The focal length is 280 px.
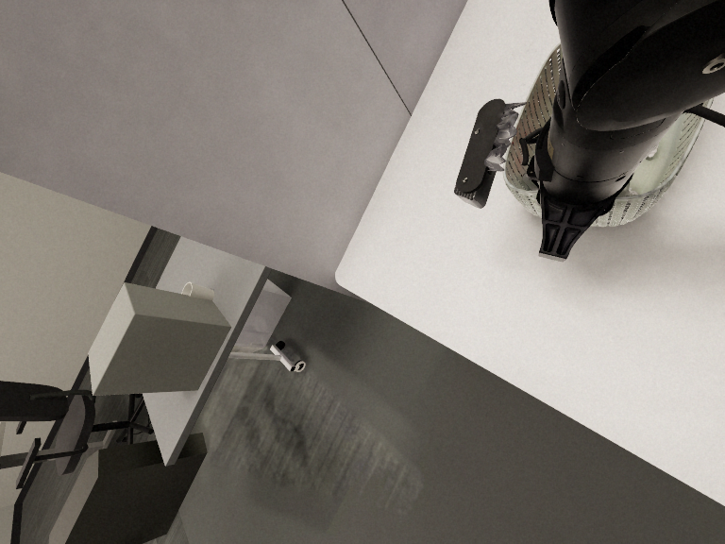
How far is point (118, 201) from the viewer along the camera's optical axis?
31.6cm

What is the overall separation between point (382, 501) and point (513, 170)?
1304 mm

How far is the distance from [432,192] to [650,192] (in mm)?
303

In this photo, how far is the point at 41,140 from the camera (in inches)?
10.37

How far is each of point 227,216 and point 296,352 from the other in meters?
1.348

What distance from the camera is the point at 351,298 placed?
4.938 ft

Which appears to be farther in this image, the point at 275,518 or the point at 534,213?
the point at 275,518

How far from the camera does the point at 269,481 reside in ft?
4.863

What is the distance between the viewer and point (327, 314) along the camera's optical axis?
1.575 m

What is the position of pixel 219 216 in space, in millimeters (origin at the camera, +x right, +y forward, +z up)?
(-200, 397, 77)

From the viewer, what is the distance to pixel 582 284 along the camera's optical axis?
0.351m

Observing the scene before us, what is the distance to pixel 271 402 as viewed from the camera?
163.1cm

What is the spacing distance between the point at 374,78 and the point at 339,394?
1.297 meters

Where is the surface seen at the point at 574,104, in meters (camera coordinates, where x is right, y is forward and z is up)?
(0.091, 0.121, 0.072)

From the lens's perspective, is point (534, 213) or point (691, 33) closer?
point (691, 33)

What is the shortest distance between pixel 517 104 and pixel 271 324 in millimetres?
1748

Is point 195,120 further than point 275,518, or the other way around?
point 275,518

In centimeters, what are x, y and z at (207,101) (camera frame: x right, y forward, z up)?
(-18.8, 34.2, 20.6)

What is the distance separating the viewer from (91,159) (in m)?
0.290

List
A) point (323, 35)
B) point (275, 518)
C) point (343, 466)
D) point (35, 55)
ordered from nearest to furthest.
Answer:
point (35, 55) < point (323, 35) < point (343, 466) < point (275, 518)

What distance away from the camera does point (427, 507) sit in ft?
3.398

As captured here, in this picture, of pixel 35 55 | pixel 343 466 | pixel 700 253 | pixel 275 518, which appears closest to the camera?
pixel 35 55

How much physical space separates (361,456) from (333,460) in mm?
158
